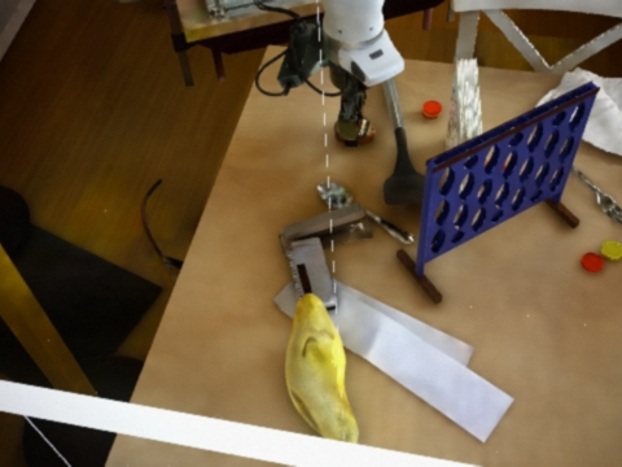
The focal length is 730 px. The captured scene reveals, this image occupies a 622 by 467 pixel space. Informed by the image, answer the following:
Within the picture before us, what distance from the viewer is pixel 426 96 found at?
128.6 cm

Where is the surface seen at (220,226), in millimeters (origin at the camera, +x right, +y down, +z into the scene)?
(-140, -11, 1133)

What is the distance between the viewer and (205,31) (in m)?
1.474

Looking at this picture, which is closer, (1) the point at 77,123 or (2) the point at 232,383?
(2) the point at 232,383

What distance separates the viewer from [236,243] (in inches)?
43.75

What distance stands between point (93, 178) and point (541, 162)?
157.4 cm

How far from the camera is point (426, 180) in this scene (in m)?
0.885

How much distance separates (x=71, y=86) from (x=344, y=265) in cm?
173.8

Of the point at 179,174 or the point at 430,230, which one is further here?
the point at 179,174

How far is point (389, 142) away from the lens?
1.224 metres

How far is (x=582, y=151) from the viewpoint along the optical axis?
1190mm

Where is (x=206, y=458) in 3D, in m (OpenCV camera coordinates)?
(-0.130, 0.280, 0.911)

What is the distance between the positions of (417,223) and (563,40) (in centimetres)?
168.7

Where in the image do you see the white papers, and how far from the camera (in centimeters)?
(483, 401), 93.4 centimeters

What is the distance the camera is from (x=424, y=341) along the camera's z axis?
99.0 centimetres

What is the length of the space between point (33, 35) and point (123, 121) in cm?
61.4

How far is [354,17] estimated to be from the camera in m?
0.991

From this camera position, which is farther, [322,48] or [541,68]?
[541,68]
